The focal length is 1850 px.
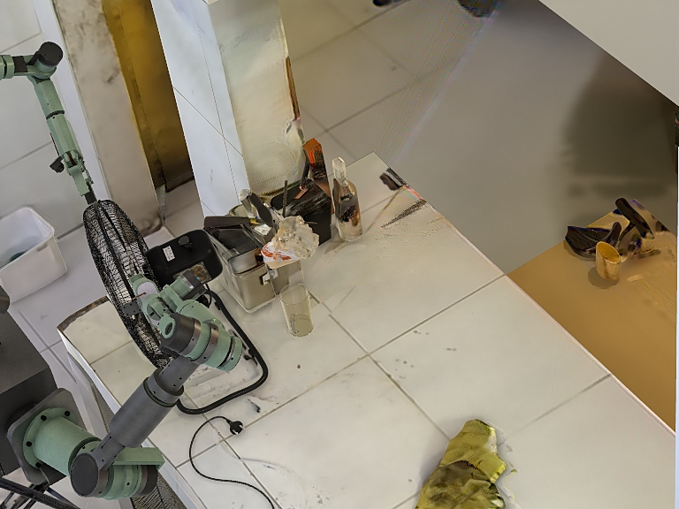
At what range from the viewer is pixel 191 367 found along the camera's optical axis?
330.7 centimetres

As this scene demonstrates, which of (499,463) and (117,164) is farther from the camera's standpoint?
(117,164)

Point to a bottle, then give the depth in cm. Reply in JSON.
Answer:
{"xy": [351, 206], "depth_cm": 448.4}

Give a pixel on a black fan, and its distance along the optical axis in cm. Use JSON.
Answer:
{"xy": [167, 254], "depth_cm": 413.7}

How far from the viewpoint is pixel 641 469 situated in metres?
3.98

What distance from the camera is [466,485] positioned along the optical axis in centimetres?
397.7

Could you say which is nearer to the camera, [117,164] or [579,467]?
[579,467]

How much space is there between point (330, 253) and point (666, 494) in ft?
3.54

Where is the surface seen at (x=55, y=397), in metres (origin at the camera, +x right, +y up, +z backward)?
(-0.558, -0.280, -3.630)

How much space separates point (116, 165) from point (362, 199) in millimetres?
1291

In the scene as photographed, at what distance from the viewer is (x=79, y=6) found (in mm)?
5284

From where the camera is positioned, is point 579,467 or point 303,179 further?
point 303,179

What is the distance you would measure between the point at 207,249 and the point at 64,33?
1.43 metres

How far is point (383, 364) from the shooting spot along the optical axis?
4.28 meters

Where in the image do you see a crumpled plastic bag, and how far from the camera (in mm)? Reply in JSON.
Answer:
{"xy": [294, 247], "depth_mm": 4276}

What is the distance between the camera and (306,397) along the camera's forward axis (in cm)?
423.9

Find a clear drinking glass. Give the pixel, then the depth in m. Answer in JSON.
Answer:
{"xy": [299, 294], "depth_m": 4.349}

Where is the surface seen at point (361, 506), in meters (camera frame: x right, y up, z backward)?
(0.047, -0.547, -4.005)

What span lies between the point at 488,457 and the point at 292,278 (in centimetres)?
72.5

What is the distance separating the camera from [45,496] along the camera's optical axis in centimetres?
475.8

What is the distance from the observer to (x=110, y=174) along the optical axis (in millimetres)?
5719
